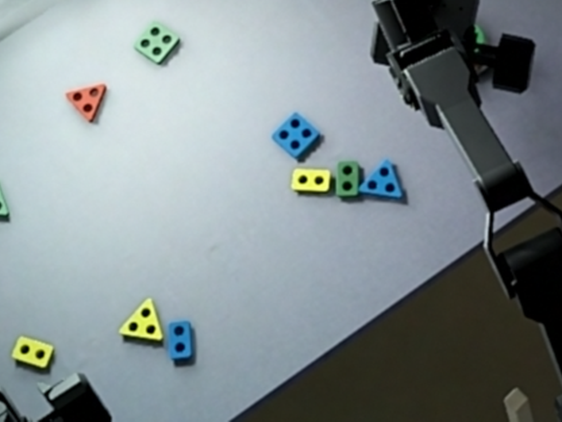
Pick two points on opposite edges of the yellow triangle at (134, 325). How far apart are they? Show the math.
Physical span ≈ 4.6 cm
Endpoints: (120, 330), (157, 319)
Span in the image = √((157 - 120)² + (330 - 319)²) = 39 px
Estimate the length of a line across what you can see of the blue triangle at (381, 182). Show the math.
Physical span ≈ 4.6 cm
Endpoints: (359, 190), (395, 177)
Span in the image = √((395 - 359)² + (190 - 177)²) = 38 px
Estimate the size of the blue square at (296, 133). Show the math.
Physical span ≈ 4.4 cm
Endpoints: (282, 148), (307, 123)
Span in the image = √((307 - 282)² + (148 - 123)²) = 35 px
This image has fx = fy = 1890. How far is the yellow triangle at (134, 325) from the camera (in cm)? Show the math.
Distance from the camera = focal length × physical span / span in the image = 1890 × 4.6 / 39 = 222.9 cm
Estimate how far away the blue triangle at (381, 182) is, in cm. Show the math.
Distance from the camera = focal length × physical span / span in the image = 1890 × 4.6 / 38 = 228.8 cm
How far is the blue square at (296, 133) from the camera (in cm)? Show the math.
Distance from the camera = focal length × physical span / span in the image = 1890 × 4.4 / 35 = 237.6 cm
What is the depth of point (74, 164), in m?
2.354
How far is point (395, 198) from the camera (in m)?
2.273
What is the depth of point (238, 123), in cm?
235.0
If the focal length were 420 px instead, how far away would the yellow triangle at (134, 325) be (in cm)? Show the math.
Distance from the camera = focal length × physical span / span in the image = 420 × 4.6 / 39 = 49.5 cm
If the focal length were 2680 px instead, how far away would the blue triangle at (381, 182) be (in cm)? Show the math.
Distance from the camera = focal length × physical span / span in the image = 2680 × 4.6 / 38 = 324.4 cm
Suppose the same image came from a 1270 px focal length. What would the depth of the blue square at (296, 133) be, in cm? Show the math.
Distance from the camera = focal length × physical span / span in the image = 1270 × 4.4 / 35 = 159.7 cm
